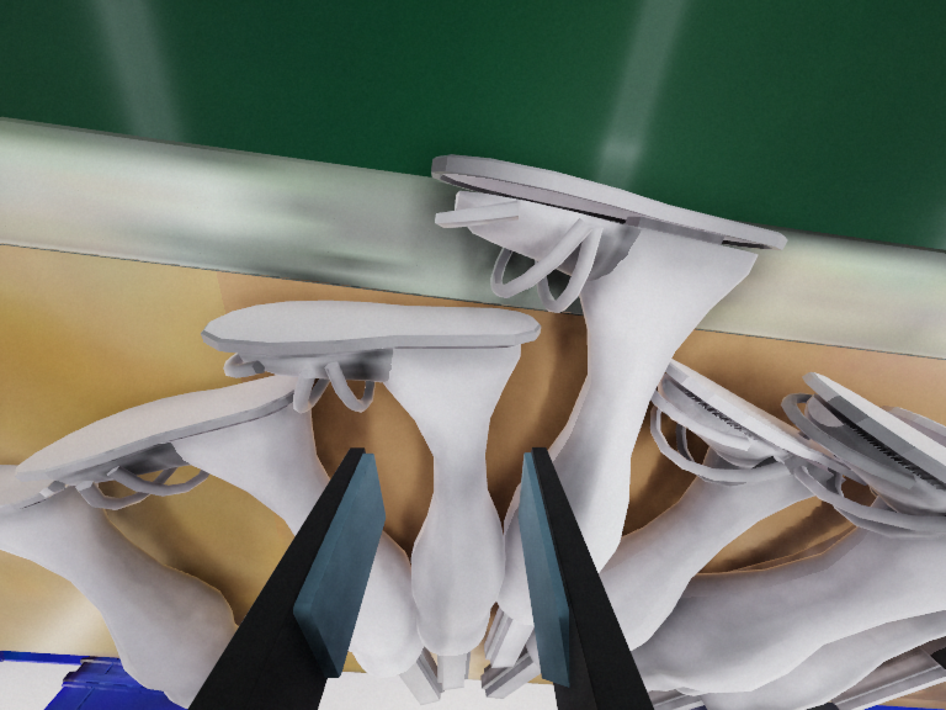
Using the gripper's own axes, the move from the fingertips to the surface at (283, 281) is 57 millimetres to the left, 56 millimetres up and 36 millimetres forward.
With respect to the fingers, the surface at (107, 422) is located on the left.
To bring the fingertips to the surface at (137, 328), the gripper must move 116 millimetres to the left, 39 millimetres up and 37 millimetres forward.
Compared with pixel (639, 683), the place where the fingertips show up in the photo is higher.
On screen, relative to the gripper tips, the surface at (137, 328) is higher.
